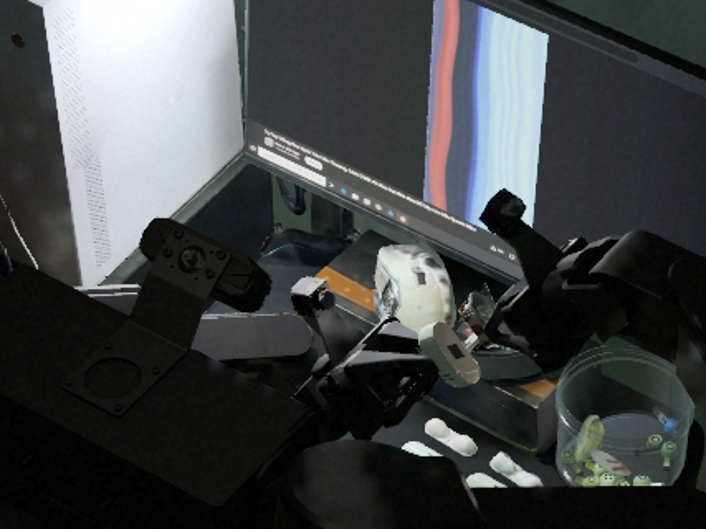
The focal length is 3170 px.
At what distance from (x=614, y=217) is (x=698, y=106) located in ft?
0.544

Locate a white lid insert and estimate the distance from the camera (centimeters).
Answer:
[440, 433], 289.8 centimeters

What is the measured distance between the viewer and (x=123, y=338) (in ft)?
7.204

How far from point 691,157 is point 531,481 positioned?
374 millimetres

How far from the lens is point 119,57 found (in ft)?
9.230

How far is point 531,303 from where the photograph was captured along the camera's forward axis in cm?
248.3

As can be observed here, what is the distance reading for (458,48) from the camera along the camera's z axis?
8.968ft

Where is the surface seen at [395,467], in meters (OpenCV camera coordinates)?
(0.029, 0.136, 2.128)

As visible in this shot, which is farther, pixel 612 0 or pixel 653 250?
pixel 612 0

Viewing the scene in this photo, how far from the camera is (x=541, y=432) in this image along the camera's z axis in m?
2.865

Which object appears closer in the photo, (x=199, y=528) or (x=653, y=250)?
(x=199, y=528)

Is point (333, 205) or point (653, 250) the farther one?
point (333, 205)

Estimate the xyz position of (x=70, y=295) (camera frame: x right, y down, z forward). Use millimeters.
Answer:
(-199, 22, 2232)

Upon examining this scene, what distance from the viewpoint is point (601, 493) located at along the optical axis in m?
2.167

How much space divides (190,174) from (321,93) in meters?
0.190

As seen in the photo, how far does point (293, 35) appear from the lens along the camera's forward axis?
112.26 inches

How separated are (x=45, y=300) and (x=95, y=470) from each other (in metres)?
0.146

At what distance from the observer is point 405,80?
2794 mm
